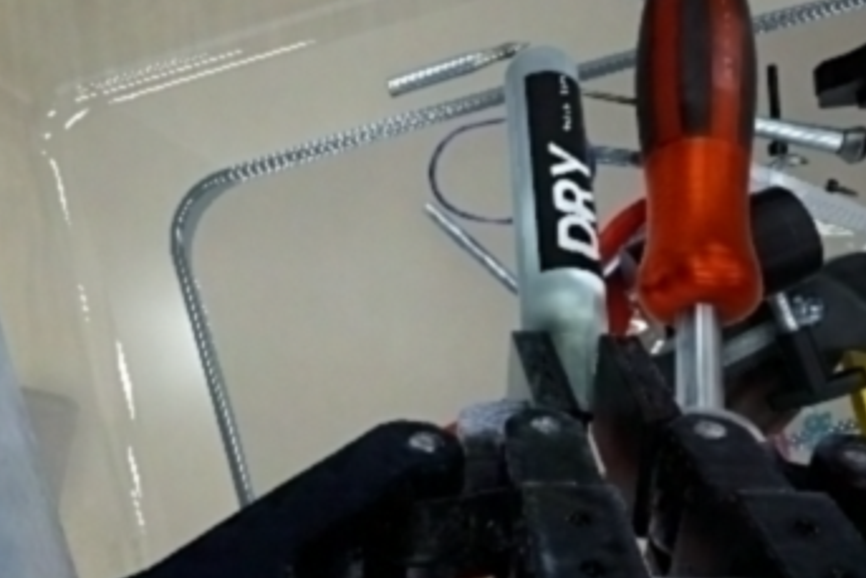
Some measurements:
Say how the jaws should travel, in their own frame, to arrive at the red-black screwdriver @ 682,278. No need to be exact. -> 3 cm right, then 1 cm up, then 4 cm forward
Could you estimate how far the steel hex key @ 427,210 is from the fingertips of the gripper? No need to be exact. -> 11 cm
